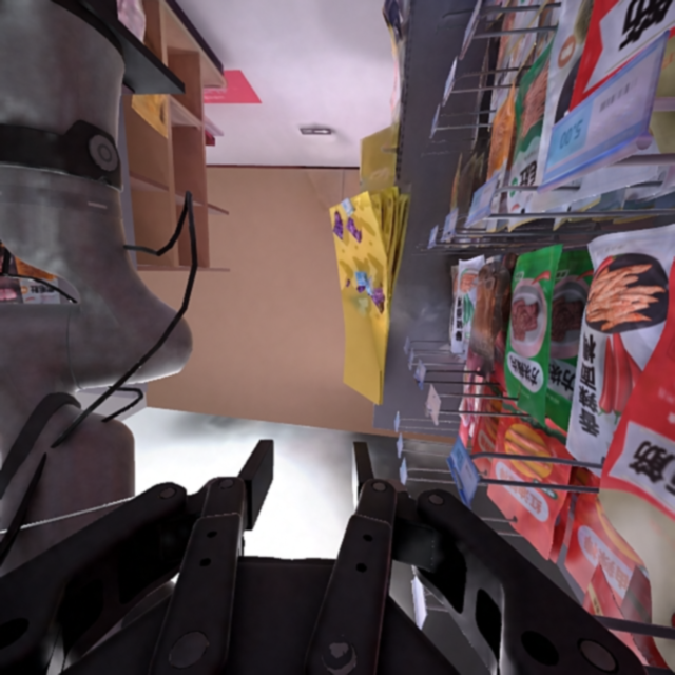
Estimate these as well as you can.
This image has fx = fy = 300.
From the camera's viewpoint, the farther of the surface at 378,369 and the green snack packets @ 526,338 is the surface at 378,369.
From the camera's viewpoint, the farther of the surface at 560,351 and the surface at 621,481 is the surface at 560,351.
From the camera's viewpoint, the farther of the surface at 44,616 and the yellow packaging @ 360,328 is the yellow packaging @ 360,328.
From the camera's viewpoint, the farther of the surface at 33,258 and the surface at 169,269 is the surface at 169,269.
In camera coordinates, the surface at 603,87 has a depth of 157 mm.
